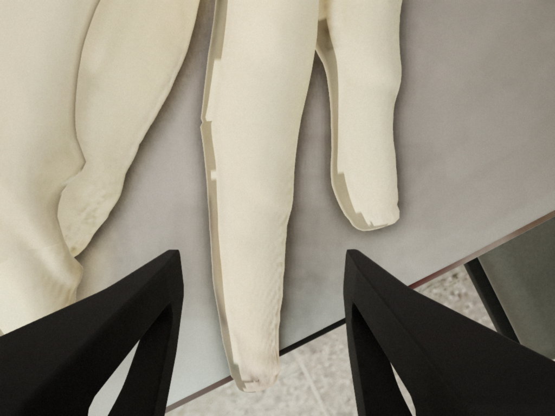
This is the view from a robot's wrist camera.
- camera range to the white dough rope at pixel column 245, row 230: 173 mm
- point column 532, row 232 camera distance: 867 mm
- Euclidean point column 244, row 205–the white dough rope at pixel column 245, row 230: 9 mm
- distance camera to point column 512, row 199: 193 mm
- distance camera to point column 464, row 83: 193 mm
